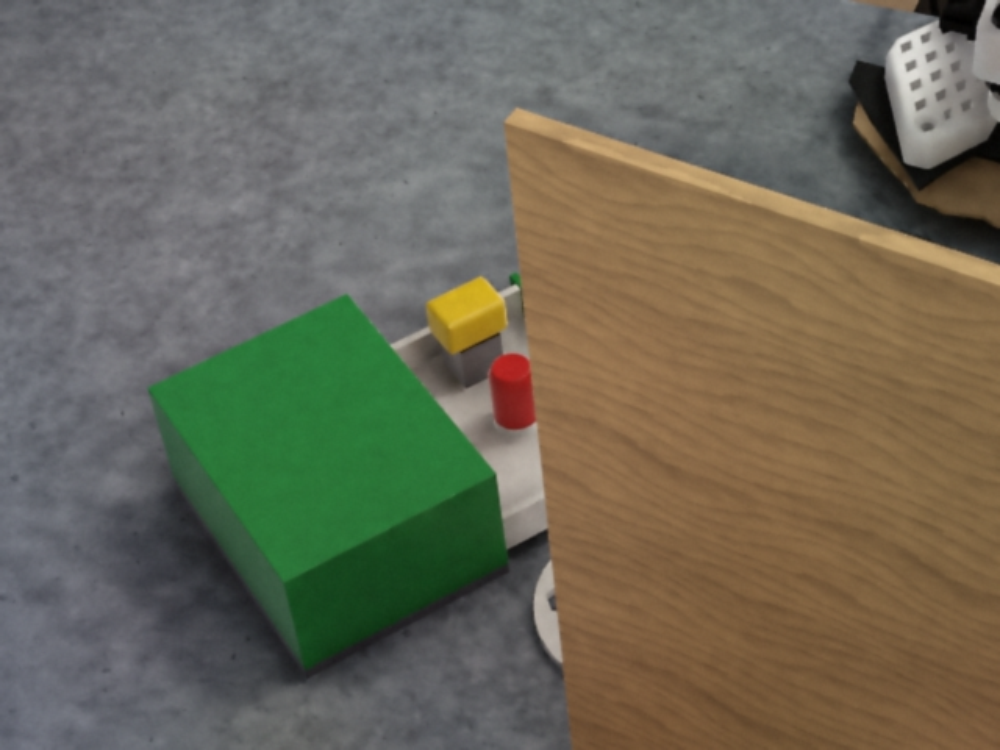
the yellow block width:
0.7 inches
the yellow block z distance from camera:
27.7 inches
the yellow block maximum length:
1.0 inches
